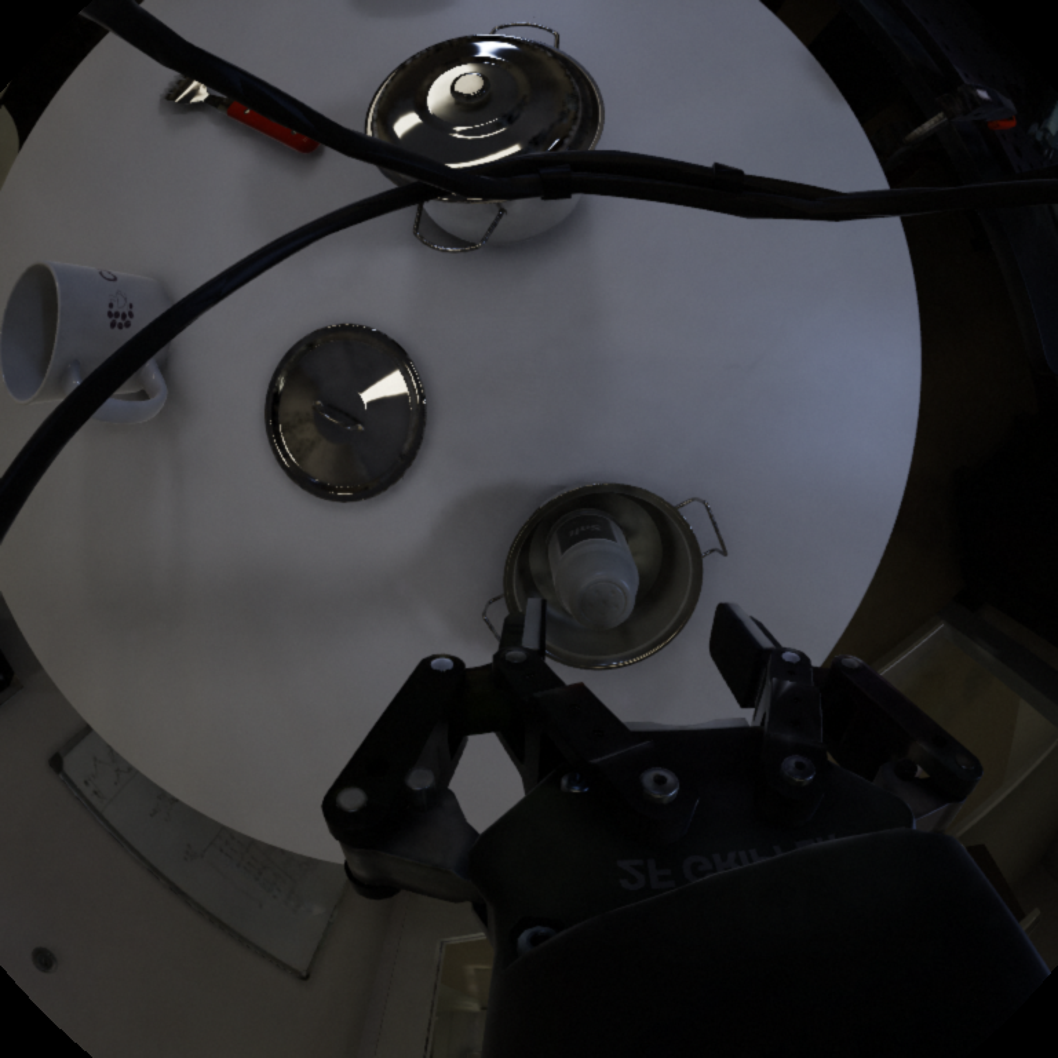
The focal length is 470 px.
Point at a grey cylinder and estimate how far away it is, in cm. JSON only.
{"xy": [587, 591], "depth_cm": 19.0}
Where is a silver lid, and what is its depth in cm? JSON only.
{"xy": [338, 415], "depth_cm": 24.0}
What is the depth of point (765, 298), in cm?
22.0
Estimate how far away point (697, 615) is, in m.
0.274
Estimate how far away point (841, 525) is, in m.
0.256
